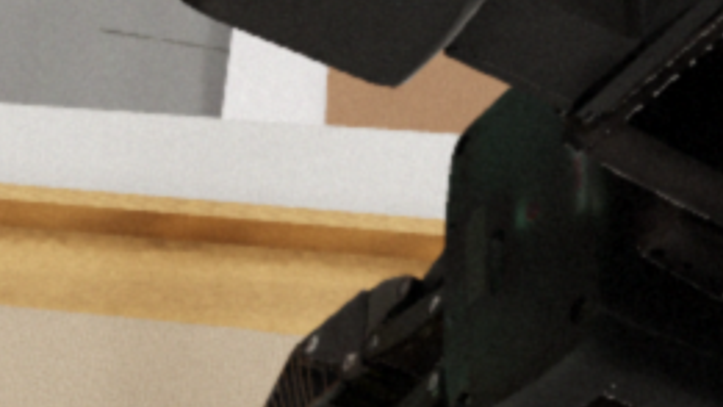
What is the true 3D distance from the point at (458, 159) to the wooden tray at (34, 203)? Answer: Around 28.9 cm, point to point.
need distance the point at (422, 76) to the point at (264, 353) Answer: Looks like 108.2 cm.
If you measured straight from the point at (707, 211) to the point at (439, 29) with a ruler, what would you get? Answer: About 6.8 cm.
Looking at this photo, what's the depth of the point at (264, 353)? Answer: The camera is 57.1 cm from the point at (264, 353).
